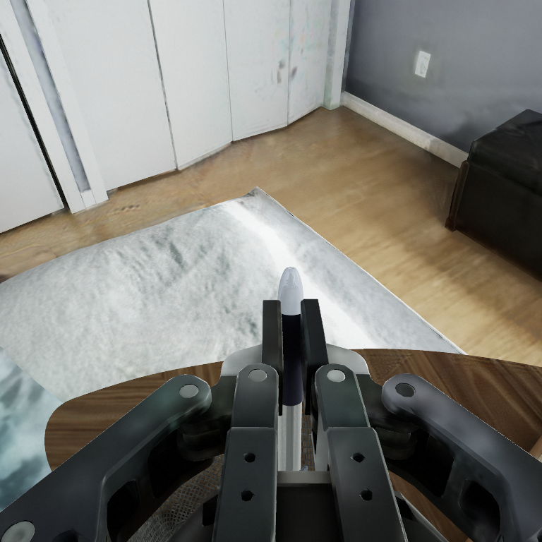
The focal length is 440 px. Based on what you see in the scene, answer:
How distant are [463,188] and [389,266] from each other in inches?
17.43

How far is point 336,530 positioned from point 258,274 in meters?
0.99

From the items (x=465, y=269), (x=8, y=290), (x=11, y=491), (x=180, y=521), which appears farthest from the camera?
(x=465, y=269)

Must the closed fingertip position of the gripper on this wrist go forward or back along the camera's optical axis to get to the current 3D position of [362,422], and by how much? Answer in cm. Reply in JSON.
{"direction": "back", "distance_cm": 6.0}

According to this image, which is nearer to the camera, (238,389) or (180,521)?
(238,389)

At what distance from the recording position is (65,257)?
1.16 m

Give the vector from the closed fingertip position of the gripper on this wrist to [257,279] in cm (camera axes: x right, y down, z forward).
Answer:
(-3.9, 0.2, 89.0)

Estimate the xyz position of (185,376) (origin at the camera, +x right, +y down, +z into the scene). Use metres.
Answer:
(-0.024, 0.030, 0.125)

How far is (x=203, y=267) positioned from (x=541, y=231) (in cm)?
128.6

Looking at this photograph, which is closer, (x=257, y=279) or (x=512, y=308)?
(x=257, y=279)

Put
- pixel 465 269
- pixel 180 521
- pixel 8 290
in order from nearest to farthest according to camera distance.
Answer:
pixel 180 521, pixel 8 290, pixel 465 269

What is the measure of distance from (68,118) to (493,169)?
1702 millimetres

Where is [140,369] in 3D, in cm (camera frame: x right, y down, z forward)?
(-25.8, 19.4, 87.2)

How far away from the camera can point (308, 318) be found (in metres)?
0.15

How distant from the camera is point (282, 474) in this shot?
0.10 metres

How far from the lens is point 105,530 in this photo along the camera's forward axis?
9.4 centimetres

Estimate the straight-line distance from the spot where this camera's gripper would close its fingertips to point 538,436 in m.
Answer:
0.24

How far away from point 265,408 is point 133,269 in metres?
1.02

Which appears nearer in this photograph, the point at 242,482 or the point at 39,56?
the point at 242,482

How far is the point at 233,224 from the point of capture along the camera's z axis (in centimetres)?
125.7

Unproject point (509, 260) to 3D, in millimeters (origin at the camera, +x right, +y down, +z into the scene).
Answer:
(966, -44, 1796)

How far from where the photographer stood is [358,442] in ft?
0.33

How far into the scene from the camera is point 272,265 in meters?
1.11

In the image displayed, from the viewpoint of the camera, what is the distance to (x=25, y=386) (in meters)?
0.78

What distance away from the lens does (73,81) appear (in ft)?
5.95

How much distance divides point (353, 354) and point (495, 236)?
74.14 inches

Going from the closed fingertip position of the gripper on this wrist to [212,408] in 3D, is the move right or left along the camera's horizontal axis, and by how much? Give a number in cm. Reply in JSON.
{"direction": "left", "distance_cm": 2.4}
